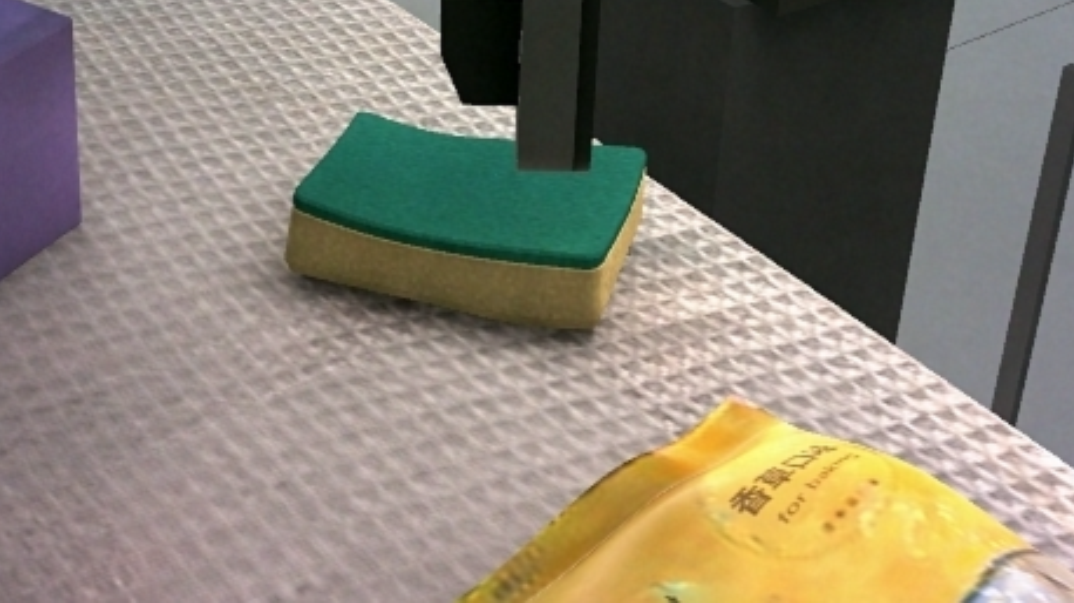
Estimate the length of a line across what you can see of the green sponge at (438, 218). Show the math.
Real size ≈ 9.9 cm
Endpoints: (293, 199), (630, 243)
Apparent size = √((630 − 293)² + (243 − 199)²) = 340 px
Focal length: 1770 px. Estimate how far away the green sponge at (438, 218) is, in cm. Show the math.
Distance = focal length × real size ÷ apparent size = 1770 × 9.9 ÷ 340 = 51.5 cm
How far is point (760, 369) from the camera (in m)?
0.507
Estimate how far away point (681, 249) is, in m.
0.559
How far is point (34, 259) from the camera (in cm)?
52.7
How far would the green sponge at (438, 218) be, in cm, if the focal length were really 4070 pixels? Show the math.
Distance = focal length × real size ÷ apparent size = 4070 × 9.9 ÷ 340 = 118.5 cm
